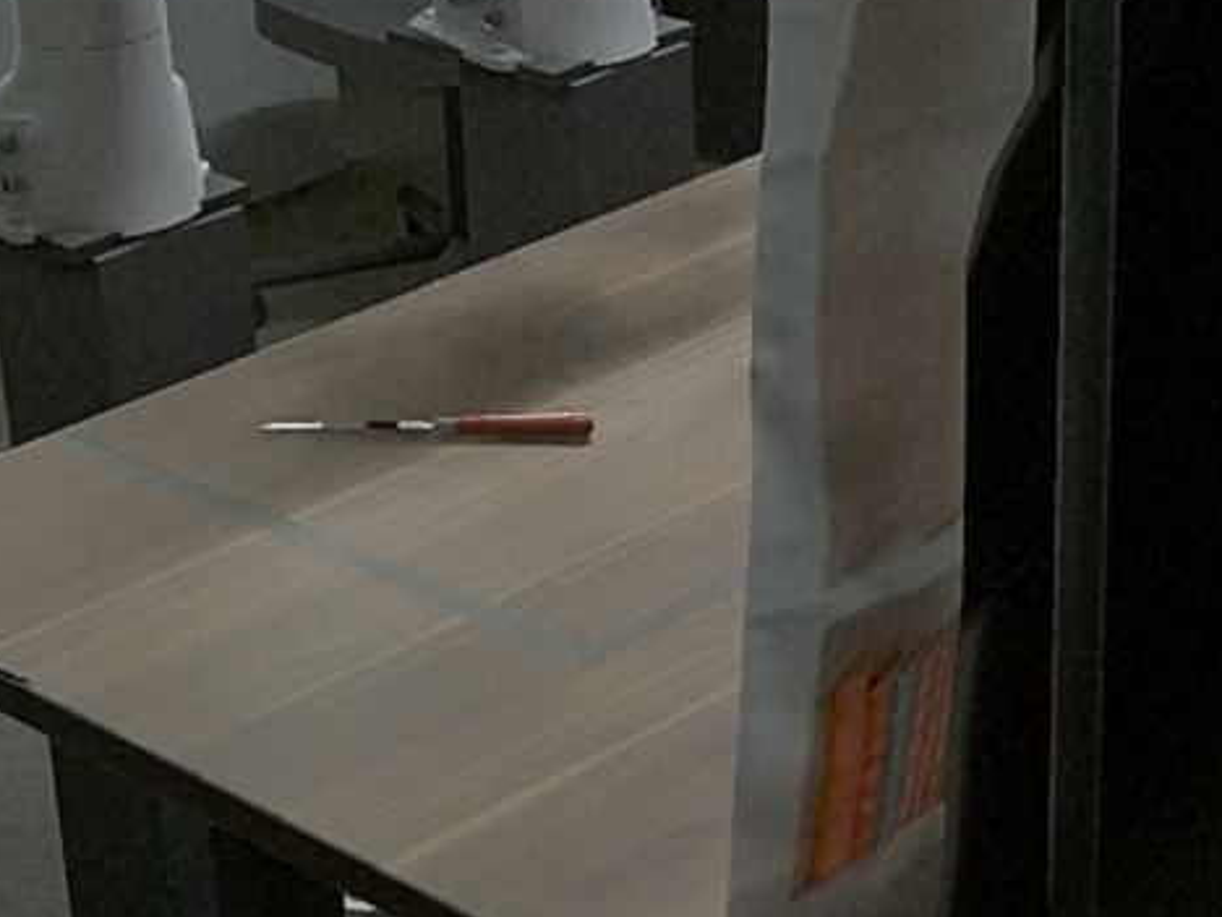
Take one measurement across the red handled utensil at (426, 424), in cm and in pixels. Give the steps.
Real span ≈ 21.0 cm
Edge pixels: (271, 424), (592, 424)
Apparent span = 592 − 271 = 321 px
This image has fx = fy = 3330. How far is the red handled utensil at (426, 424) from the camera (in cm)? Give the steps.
Distance from the camera = focal length × real span / apparent span = 3330 × 21.0 / 321 = 217.9 cm
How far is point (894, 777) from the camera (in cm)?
156.0
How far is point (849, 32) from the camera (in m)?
1.38
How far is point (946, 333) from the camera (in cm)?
147.3
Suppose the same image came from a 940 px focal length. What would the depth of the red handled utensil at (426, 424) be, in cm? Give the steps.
Distance from the camera = focal length × real span / apparent span = 940 × 21.0 / 321 = 61.5 cm
